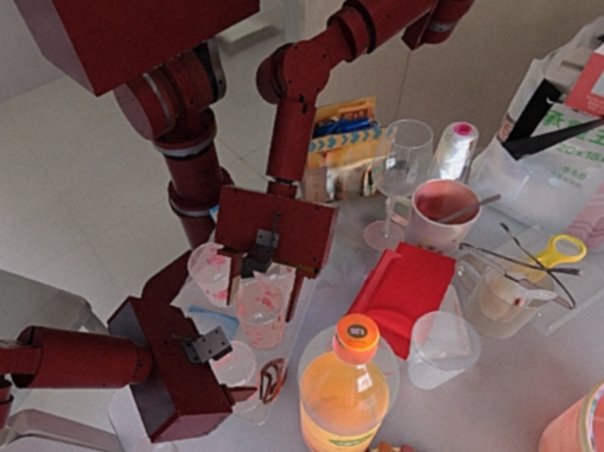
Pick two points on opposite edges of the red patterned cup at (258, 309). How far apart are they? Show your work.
Physical size ≈ 10.1 cm
Endpoints: (258, 279), (258, 349)
Size in the image = 349 - 279 = 70 px
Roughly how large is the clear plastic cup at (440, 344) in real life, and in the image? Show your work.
Physical size ≈ 8.7 cm
Endpoints: (408, 363), (472, 326)
Size in the image = sqrt((472 - 408)^2 + (363 - 326)^2) = 74 px
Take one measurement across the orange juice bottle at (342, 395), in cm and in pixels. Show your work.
Physical size ≈ 7.5 cm
Endpoints: (299, 385), (390, 408)
Size in the image = sqrt((390 - 299)^2 + (408 - 385)^2) = 94 px
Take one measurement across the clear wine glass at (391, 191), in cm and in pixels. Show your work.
Physical size ≈ 20.9 cm
Endpoints: (370, 246), (419, 121)
Size in the image = sqrt((419 - 370)^2 + (246 - 121)^2) = 134 px
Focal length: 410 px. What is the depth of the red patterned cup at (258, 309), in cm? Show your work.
Depth = focal length * physical size / size in the image = 410 * 10.1 / 70 = 59.2 cm
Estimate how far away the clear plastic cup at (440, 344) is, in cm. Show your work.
Depth = focal length * physical size / size in the image = 410 * 8.7 / 74 = 48.2 cm
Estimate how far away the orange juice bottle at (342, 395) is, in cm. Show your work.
Depth = focal length * physical size / size in the image = 410 * 7.5 / 94 = 32.7 cm
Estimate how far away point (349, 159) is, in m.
0.662
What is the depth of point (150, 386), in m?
0.370
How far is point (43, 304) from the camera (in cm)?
107.9
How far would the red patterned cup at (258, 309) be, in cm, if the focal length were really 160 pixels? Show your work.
Depth = focal length * physical size / size in the image = 160 * 10.1 / 70 = 23.1 cm
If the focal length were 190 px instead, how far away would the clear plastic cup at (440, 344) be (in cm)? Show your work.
Depth = focal length * physical size / size in the image = 190 * 8.7 / 74 = 22.3 cm
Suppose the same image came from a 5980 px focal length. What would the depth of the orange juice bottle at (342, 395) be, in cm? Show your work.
Depth = focal length * physical size / size in the image = 5980 * 7.5 / 94 = 477.1 cm
